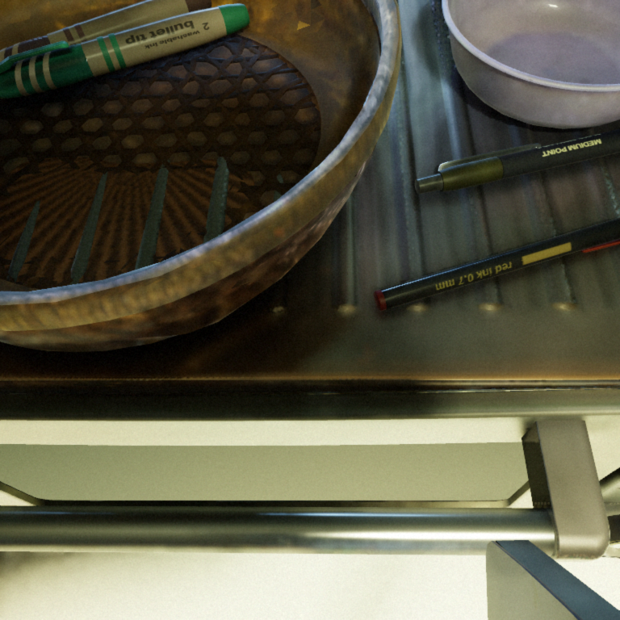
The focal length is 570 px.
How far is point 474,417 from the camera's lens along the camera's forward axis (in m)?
0.205

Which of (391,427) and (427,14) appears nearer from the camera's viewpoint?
(391,427)

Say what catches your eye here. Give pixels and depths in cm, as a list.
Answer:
- green marker [88,56]: 29.0 cm
- black pen [450,282]: 22.5 cm

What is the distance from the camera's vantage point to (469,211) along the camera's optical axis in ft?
0.819

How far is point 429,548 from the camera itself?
0.639 feet

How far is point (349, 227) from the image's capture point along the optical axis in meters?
0.249

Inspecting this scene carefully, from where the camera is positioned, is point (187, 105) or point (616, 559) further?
point (616, 559)

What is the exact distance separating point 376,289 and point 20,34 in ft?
0.812

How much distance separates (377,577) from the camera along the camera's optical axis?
0.407 meters

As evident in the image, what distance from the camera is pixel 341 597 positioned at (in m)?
0.402

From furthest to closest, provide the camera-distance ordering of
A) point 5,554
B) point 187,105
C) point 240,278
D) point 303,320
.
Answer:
point 5,554
point 187,105
point 303,320
point 240,278

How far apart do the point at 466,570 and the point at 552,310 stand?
0.853 ft

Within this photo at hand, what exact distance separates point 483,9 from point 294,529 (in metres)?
0.272

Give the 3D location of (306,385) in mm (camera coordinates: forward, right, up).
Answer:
(214, -1, -28)

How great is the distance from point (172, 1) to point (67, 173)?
112 millimetres

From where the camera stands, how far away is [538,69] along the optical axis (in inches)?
11.46

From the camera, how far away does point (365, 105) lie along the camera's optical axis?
0.204 m

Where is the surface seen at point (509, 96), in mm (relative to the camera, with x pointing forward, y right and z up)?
(251, 87, 93)
